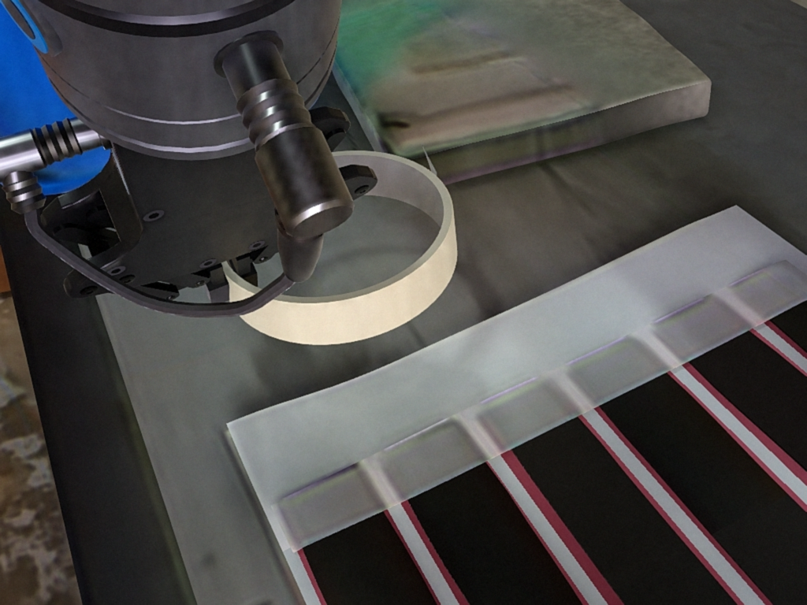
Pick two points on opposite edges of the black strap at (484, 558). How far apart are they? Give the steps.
Actual span ≈ 2.7 cm
Endpoints: (453, 579), (531, 527)
Apparent span = sqrt((531 - 453)^2 + (579 - 527)^2) = 94 px
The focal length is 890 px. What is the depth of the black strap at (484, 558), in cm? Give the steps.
Depth = focal length * actual span / apparent span = 890 * 2.7 / 94 = 25.6 cm
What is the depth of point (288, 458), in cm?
28.5
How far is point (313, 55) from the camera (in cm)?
15.0
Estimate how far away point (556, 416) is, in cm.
28.3
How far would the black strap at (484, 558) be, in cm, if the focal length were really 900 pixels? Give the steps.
Depth = focal length * actual span / apparent span = 900 * 2.7 / 94 = 25.9 cm
